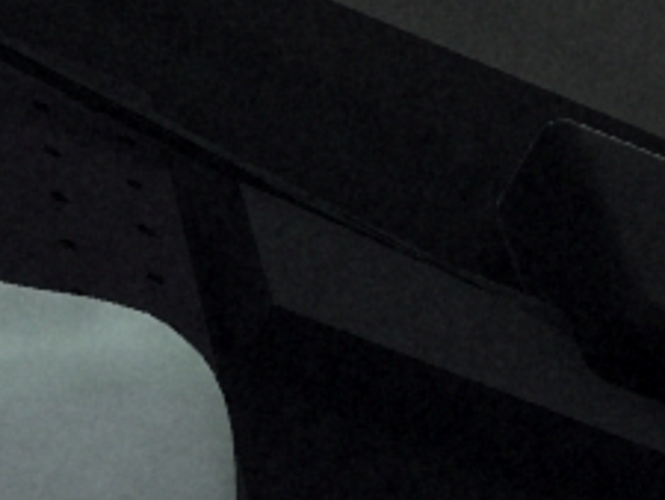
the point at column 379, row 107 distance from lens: 1.40 m.
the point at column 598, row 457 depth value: 1.23 m.
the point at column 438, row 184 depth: 1.37 m.
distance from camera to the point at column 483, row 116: 1.44 m.
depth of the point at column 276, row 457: 1.16 m.
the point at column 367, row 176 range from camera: 1.35 m.
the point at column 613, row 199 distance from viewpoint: 1.31 m.
